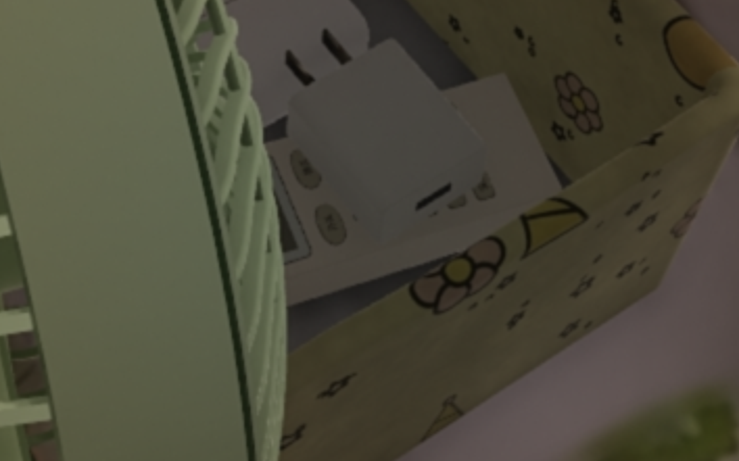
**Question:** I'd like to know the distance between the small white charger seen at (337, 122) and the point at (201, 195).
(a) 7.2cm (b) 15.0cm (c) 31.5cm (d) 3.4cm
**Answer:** c

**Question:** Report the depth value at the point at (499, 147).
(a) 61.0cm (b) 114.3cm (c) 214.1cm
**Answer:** a

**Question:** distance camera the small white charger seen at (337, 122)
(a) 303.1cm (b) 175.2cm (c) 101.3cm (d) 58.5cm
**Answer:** d

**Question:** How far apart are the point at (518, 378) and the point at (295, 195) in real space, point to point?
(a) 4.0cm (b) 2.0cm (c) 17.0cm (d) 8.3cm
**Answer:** d

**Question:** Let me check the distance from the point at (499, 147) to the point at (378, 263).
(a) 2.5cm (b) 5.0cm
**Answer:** b

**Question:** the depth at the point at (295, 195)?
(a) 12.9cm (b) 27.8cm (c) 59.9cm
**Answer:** c

